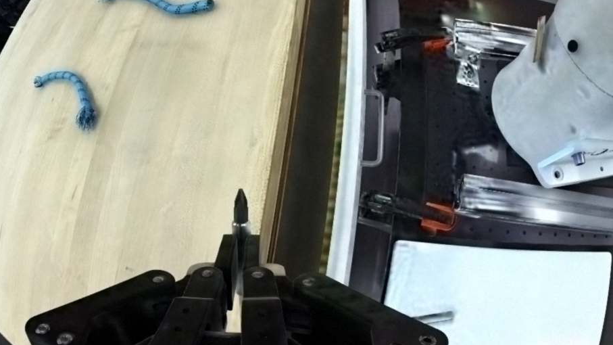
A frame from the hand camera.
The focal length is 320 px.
jaw tip to the white rectangular board near (492,296) distance ... 326 mm
